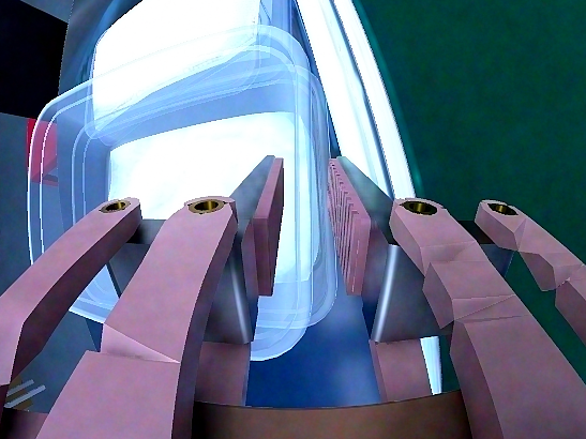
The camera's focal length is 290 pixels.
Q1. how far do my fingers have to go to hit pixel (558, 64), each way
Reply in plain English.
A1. Relative to the jaws and in their own frame, pixel (558, 64) is 0.213 m right, 0.088 m up and 0.079 m forward.

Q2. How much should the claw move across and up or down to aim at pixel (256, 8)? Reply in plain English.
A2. Depth aside, aligning with pixel (256, 8) needs a move of 0.034 m left and 0.104 m up.

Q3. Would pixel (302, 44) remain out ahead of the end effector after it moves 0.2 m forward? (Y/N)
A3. N

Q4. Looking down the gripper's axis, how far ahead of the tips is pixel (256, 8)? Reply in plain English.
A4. The approach-axis offset between the TCP and pixel (256, 8) is 0.114 m.

